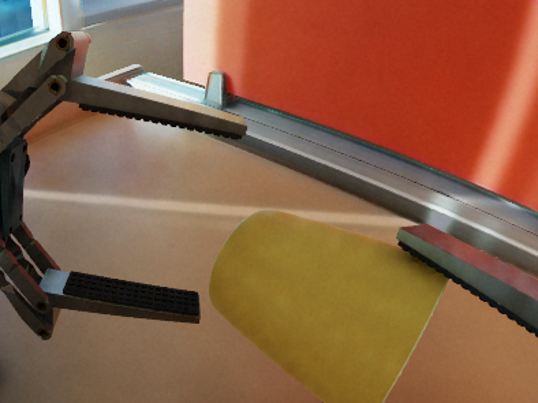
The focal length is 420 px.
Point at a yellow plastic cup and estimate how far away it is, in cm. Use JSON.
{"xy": [333, 321], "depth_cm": 13.6}
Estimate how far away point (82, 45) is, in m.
0.162
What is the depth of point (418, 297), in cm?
13.0
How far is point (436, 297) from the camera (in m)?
0.128
